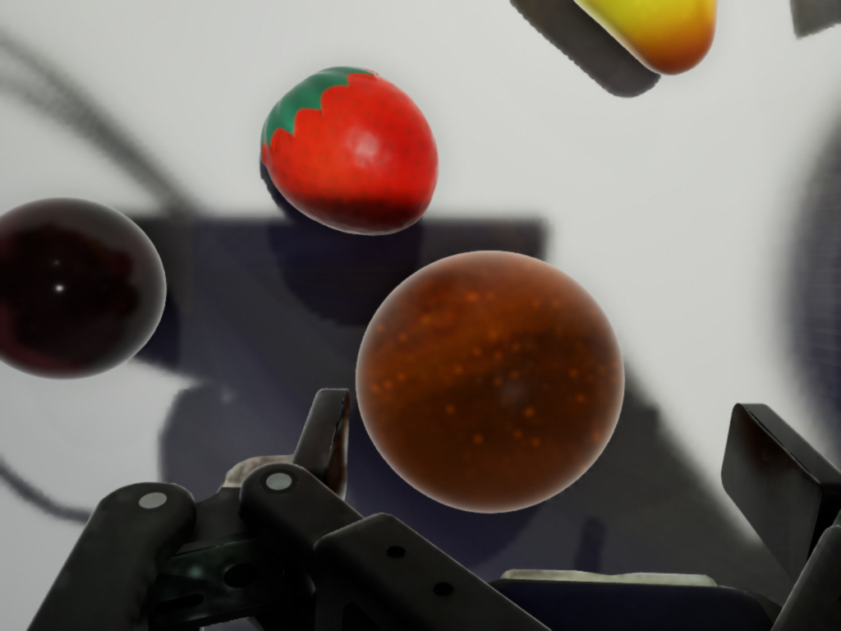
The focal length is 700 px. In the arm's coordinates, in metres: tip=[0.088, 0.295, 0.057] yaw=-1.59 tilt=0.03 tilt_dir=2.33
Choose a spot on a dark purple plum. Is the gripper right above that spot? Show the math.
Dark purple plum: at (63, 296)
Going straight down, the gripper lands at: (508, 328)
Error right in the image ≈ -0.116 m
Error up in the image ≈ 0.020 m
Image right, in the arm's axes = (cos(yaw), sin(yaw)) = (cos(-1.59), sin(-1.59)) = (-0.019, -1.000)
Image up, in the arm's axes = (-sin(yaw), cos(yaw)) = (1.000, -0.019)
Move = error right × image right + error up × image up = -0.116 × (-0.019, -1.000) + 0.020 × (1.000, -0.019) = (0.022, 0.116) m
Goal = tip + move = (0.088, 0.295) + (0.022, 0.116) = (0.110, 0.411) m
Distance to move = √(0.022² + 0.116²) = 0.118 m
Lined up (within 0.02 m)? 0.118 ≥ 0.02, so no
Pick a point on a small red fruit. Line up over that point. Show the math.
Small red fruit: at (355, 122)
Going straight down, the gripper lands at: (508, 328)
Error right in the image ≈ -0.045 m
Error up in the image ≈ 0.064 m
Image right, in the arm's axes = (cos(yaw), sin(yaw)) = (cos(-1.59), sin(-1.59)) = (-0.019, -1.000)
Image up, in the arm's axes = (-sin(yaw), cos(yaw)) = (1.000, -0.019)
Move = error right × image right + error up × image up = -0.045 × (-0.019, -1.000) + 0.064 × (1.000, -0.019) = (0.065, 0.044) m
Goal = tip + move = (0.088, 0.295) + (0.065, 0.044) = (0.153, 0.339) m
Distance to move = √(0.065² + 0.044²) = 0.078 m
Lined up before the move (within 0.02 m)? 0.078 ≥ 0.02, so no
